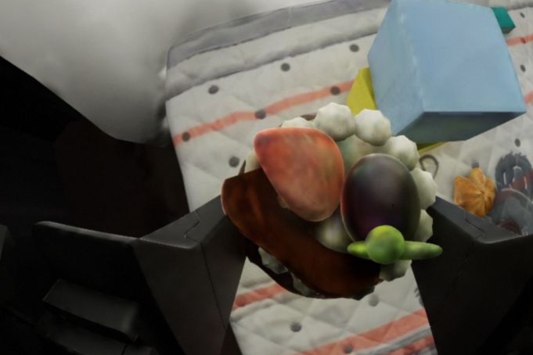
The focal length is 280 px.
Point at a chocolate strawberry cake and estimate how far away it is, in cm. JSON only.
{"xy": [340, 190], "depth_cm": 7.0}
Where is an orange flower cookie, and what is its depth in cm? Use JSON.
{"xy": [469, 193], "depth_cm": 20.0}
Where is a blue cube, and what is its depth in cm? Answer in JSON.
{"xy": [439, 55], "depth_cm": 10.4}
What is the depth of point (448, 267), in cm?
6.7
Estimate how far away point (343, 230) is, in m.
0.07
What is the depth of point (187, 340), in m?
0.05
